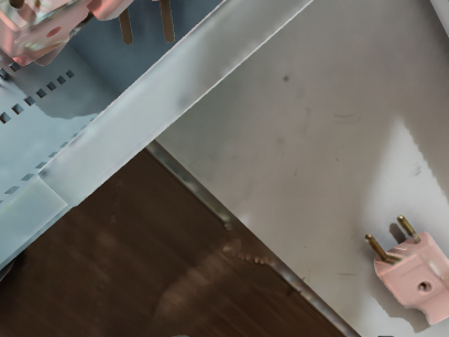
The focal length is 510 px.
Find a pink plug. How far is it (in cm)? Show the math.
Position in the image: (433, 281)
Opposite edges: (390, 290), (442, 251)
Size in the image = sqrt((442 - 390)^2 + (290 - 251)^2) = 65 px
Actual size: about 3.2 cm
Depth = focal length * actual size / size in the image = 510 * 3.2 / 65 = 25.1 cm
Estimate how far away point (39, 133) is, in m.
0.18
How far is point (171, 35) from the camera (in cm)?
21.6
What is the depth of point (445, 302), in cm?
25.9
